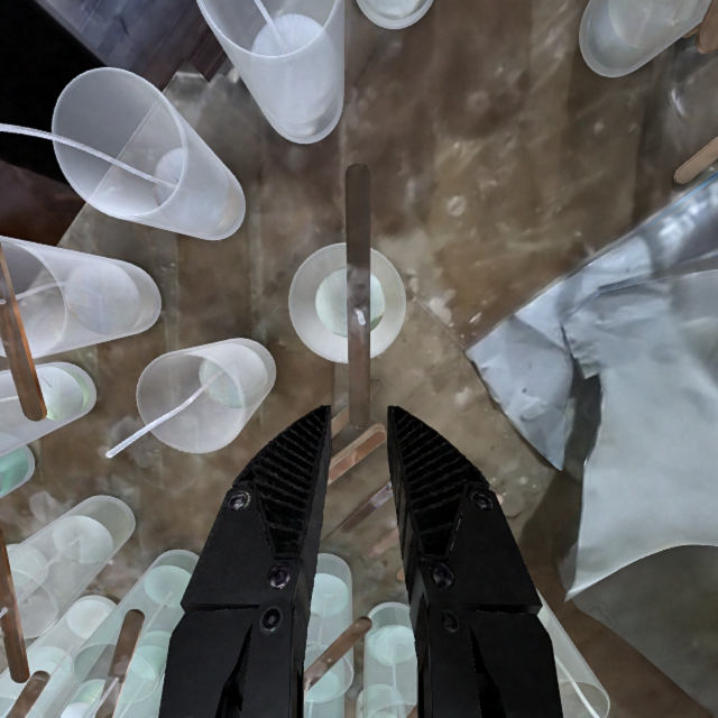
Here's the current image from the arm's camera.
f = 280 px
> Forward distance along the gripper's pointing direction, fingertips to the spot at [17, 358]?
0.021 m.
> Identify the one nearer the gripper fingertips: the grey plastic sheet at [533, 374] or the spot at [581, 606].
The grey plastic sheet at [533, 374].
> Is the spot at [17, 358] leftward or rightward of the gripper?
Left.
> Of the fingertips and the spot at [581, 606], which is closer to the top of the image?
The fingertips.
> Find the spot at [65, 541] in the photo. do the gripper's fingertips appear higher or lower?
Higher.
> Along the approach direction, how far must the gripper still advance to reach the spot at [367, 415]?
0.015 m.
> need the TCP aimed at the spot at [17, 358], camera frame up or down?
Up.
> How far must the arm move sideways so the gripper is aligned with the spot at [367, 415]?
Right by 0.004 m.
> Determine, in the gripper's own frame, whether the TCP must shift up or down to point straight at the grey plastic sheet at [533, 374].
Down.
